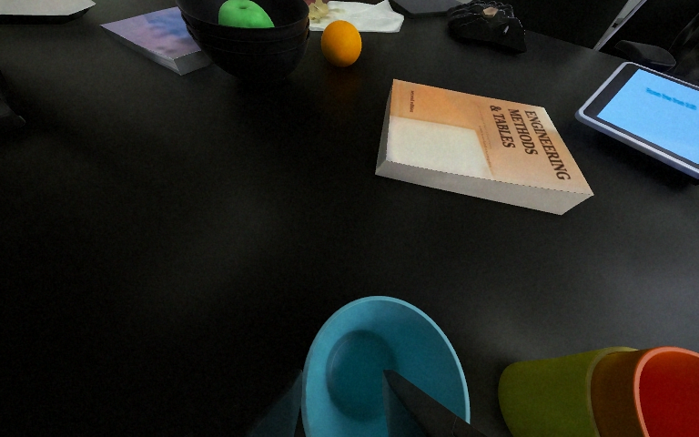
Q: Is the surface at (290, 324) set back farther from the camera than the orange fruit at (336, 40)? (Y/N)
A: N
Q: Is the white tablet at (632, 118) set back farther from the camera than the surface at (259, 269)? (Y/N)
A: Y
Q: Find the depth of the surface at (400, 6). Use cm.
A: Estimated at 63.8 cm.
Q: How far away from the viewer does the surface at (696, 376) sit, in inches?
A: Close to 4.2 in.
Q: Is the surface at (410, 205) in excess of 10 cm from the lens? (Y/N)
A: Y
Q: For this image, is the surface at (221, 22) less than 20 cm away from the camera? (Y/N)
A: N
